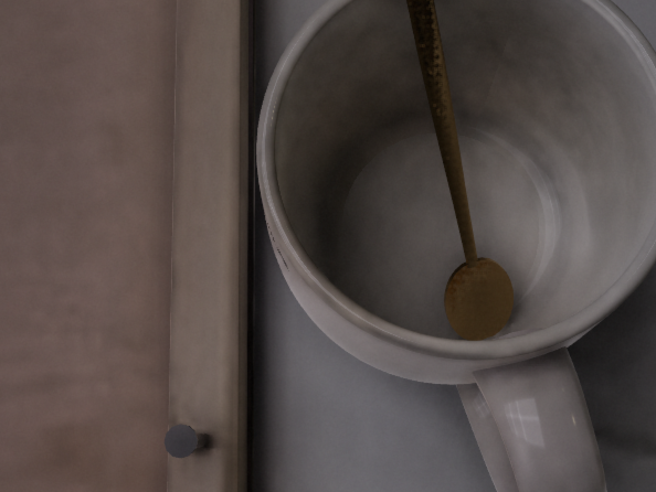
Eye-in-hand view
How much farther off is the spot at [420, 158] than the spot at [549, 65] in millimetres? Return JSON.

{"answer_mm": 34}

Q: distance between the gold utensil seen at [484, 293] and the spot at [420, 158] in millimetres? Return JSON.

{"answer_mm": 44}

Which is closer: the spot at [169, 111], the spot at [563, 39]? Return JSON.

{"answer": "spot at [563, 39]"}

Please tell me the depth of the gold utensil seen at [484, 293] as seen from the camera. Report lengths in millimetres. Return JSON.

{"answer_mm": 234}

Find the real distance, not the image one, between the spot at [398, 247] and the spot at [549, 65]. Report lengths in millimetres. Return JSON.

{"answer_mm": 64}

